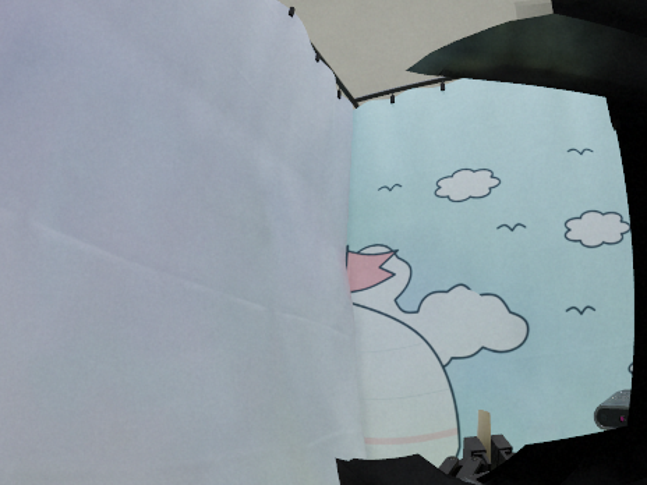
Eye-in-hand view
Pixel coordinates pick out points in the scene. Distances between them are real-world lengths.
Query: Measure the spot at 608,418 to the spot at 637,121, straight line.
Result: around 34.4 centimeters
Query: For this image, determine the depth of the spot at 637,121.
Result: around 1.3 centimeters
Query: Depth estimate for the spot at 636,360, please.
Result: around 1.2 centimeters
